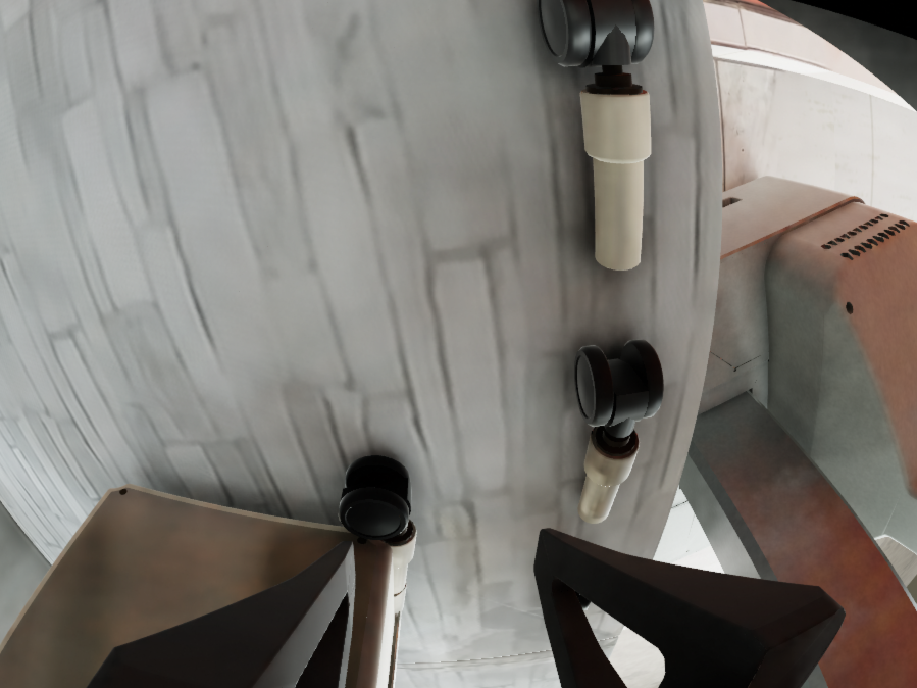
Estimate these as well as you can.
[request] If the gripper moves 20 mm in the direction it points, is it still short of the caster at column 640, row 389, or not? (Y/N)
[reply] Y
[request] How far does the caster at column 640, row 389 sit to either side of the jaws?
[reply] right: 68 mm
